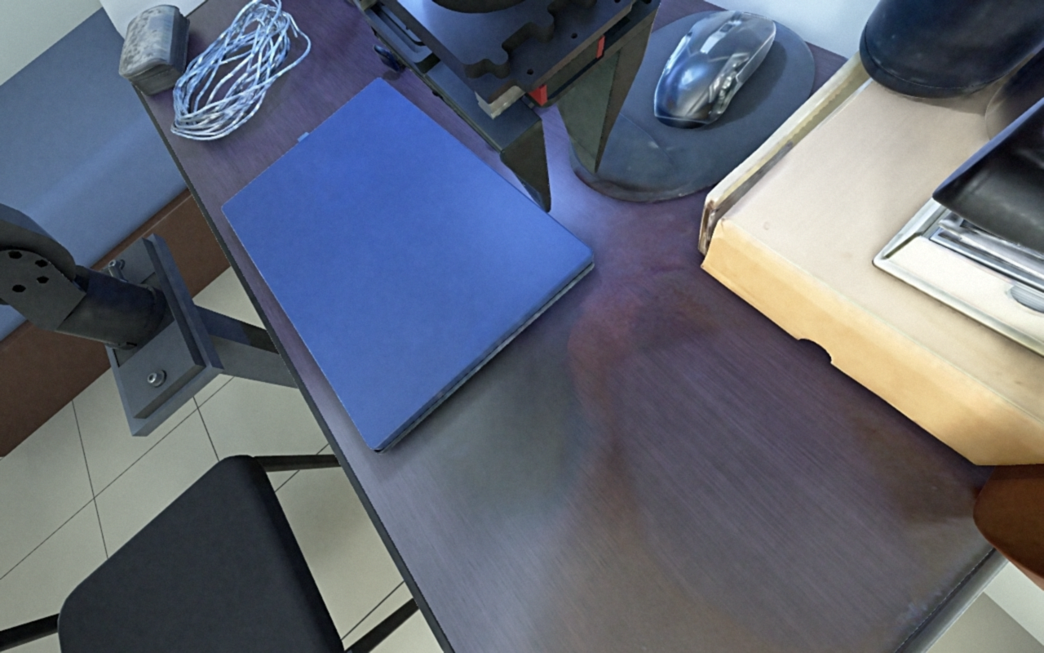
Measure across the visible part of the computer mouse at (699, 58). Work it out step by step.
Actual size ≈ 6.5 cm
Edge pixels: (679, 43), (738, 88)
Apparent size = √((738 − 679)² + (88 − 43)²) = 74 px
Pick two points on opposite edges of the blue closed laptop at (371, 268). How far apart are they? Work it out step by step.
Actual size ≈ 22.9 cm
Edge pixels: (298, 334), (488, 165)
Apparent size = √((488 − 298)² + (334 − 165)²) = 254 px
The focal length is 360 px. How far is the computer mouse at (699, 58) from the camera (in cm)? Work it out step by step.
Distance = focal length × actual size / apparent size = 360 × 6.5 / 74 = 31.6 cm
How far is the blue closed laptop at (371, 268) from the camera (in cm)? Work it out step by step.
Distance = focal length × actual size / apparent size = 360 × 22.9 / 254 = 32.5 cm
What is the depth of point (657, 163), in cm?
30.2
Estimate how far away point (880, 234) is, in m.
0.21
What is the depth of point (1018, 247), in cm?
15.9
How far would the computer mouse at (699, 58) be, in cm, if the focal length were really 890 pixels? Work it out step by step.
Distance = focal length × actual size / apparent size = 890 × 6.5 / 74 = 78.2 cm
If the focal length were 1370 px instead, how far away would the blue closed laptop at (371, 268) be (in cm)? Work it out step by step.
Distance = focal length × actual size / apparent size = 1370 × 22.9 / 254 = 123.5 cm
